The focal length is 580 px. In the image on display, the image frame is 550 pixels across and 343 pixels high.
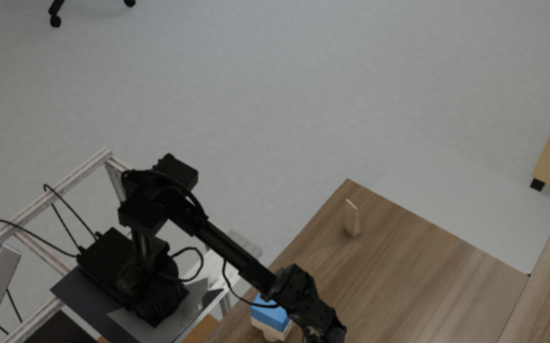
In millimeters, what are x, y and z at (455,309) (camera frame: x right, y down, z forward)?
(311, 238, 984)

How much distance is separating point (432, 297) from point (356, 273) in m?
0.14

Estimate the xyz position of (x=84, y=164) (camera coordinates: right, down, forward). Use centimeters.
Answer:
(-40.9, -1.4, 125.3)

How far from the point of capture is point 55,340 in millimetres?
1251

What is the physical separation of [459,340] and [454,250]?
0.18 metres

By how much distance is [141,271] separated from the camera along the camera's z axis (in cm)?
92.0

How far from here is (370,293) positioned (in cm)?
101.4

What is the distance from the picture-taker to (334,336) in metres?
0.76

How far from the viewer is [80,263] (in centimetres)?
102.9

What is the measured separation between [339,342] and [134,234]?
1.070 ft

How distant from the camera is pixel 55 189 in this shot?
121.8cm

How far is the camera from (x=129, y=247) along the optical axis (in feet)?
3.43

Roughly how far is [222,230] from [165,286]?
21.9cm

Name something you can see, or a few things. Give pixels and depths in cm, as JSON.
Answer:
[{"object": "natural wood rectangular block", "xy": [276, 333], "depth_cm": 92.3}]

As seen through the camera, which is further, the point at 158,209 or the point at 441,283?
the point at 441,283

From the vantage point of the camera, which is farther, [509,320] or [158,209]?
[509,320]

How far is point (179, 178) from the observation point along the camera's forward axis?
2.399 ft
